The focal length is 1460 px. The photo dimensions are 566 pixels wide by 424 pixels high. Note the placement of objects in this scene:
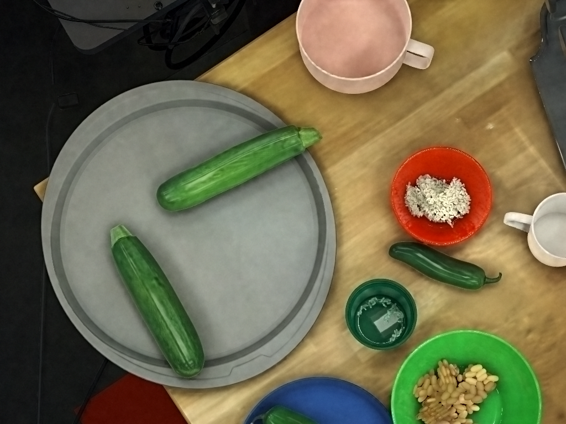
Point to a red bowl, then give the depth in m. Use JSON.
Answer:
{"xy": [472, 222], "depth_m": 1.598}

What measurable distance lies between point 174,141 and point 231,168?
0.289 feet

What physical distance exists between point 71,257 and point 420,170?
40.4cm

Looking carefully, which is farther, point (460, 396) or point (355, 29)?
point (355, 29)

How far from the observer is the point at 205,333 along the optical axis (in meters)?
1.615

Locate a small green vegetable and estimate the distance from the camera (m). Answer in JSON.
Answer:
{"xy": [472, 279], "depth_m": 1.585}

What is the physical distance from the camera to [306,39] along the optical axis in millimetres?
1661

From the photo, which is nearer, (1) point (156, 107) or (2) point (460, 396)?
(2) point (460, 396)

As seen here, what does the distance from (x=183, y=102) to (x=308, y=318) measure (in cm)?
28.8

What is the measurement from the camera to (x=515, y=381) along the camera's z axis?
61.27 inches

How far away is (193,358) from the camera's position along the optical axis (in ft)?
5.152

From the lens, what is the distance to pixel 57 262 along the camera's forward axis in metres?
1.633

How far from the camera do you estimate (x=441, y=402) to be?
5.137 ft

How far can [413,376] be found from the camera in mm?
1560

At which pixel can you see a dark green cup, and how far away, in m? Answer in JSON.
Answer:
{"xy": [377, 325], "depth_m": 1.608}

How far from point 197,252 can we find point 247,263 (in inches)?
2.26

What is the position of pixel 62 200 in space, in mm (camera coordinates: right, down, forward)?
(-250, -13, 1649)

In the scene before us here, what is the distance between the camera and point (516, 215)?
155.3 cm

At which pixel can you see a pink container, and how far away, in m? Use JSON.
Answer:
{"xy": [346, 40], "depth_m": 1.669}

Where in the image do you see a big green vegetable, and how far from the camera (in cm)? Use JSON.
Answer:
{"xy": [201, 179], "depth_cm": 160.9}

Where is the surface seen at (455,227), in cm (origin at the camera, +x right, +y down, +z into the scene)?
(19.1, 1.7, 161.8)
